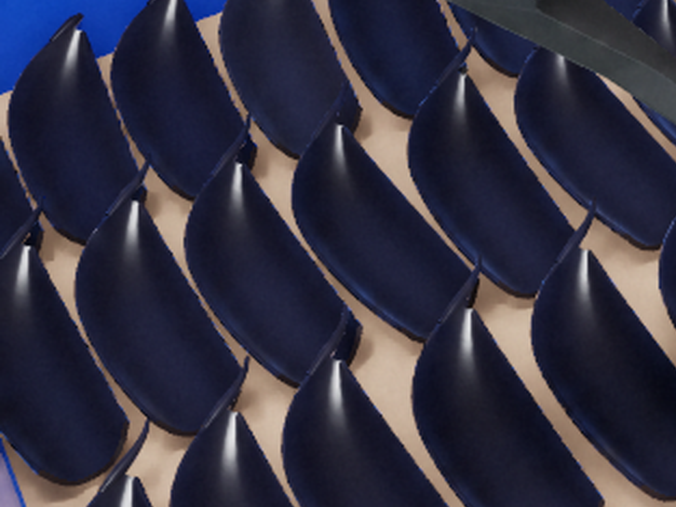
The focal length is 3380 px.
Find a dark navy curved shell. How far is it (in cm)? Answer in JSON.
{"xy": [176, 346], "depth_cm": 99.9}
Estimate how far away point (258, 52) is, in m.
1.096
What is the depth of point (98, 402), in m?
0.978
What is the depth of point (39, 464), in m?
0.953
